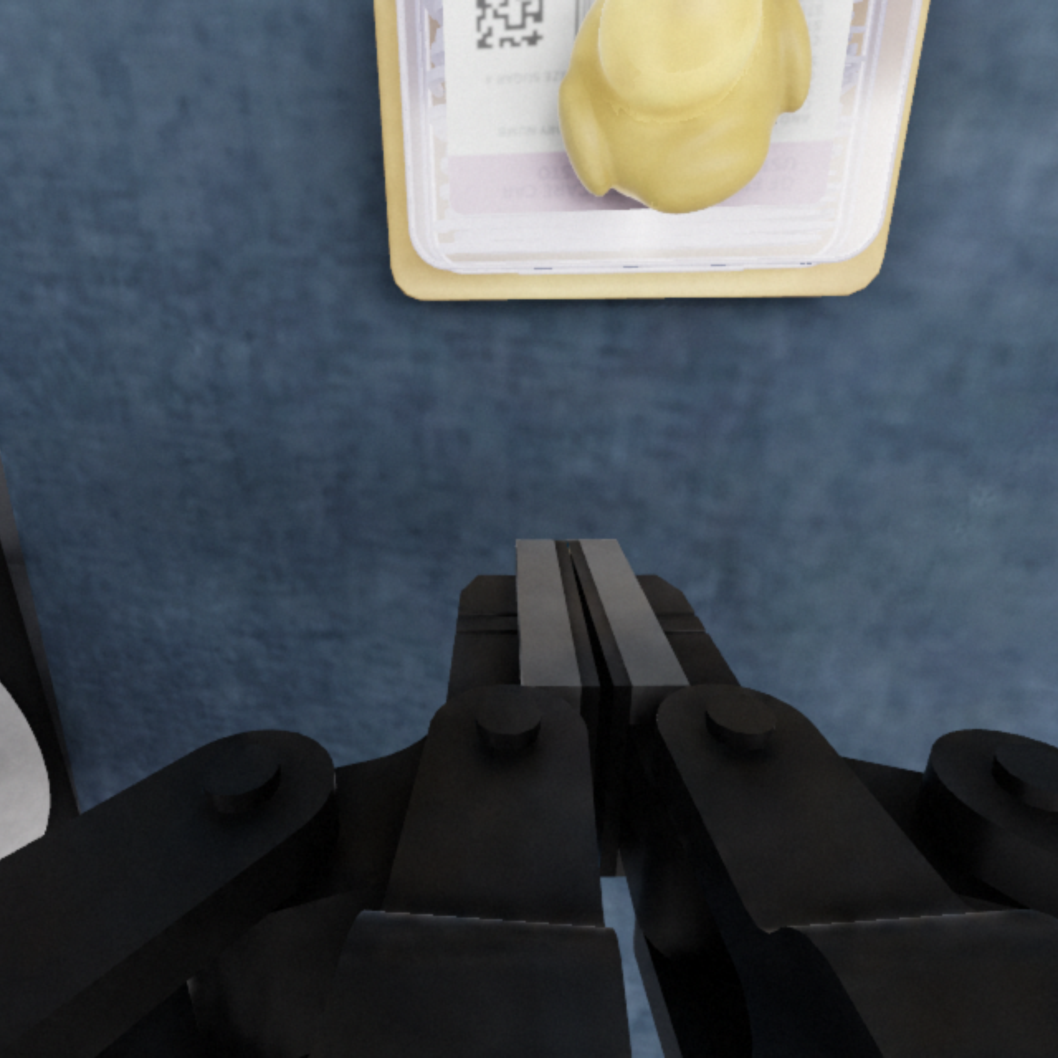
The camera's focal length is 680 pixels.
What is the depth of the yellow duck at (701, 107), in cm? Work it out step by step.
Real span ≈ 3.8 cm
Endpoints: (557, 107), (801, 107)
Apparent span = 801 - 557 = 244 px
Distance from the camera = focal length · real span / apparent span = 680 · 3.8 / 244 = 10.6 cm
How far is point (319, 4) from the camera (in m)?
0.167
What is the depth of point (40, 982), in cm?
3.3
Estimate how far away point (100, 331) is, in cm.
20.5
